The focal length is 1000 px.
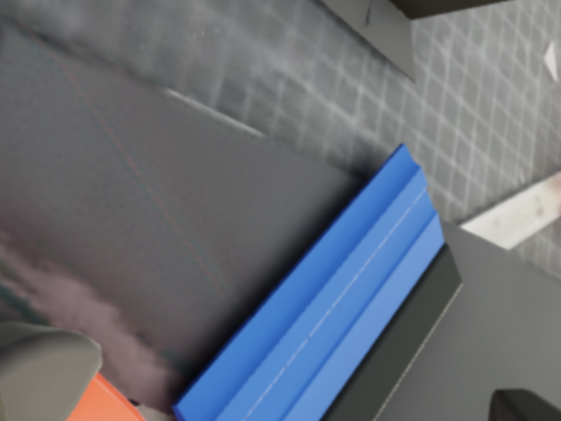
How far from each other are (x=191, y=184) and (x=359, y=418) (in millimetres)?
66

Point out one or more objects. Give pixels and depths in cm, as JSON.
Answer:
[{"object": "blue black ridged block", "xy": [398, 271], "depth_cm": 23.6}]

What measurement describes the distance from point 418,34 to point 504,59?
5.3 centimetres

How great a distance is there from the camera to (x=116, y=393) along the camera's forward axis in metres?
0.15

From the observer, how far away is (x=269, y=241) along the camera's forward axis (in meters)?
0.21

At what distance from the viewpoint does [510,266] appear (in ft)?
0.97

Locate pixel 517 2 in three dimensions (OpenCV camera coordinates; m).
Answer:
(0.077, -0.068, 0.323)

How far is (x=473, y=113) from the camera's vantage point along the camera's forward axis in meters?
0.29

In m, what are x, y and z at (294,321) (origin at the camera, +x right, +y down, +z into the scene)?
(0.003, 0.022, 0.203)

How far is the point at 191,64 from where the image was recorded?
7.79 inches

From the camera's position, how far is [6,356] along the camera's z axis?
5.31 inches

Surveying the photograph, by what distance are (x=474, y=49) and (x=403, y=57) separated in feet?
0.16

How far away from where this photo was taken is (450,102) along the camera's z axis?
11.14 inches

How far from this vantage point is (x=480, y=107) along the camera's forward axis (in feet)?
0.98
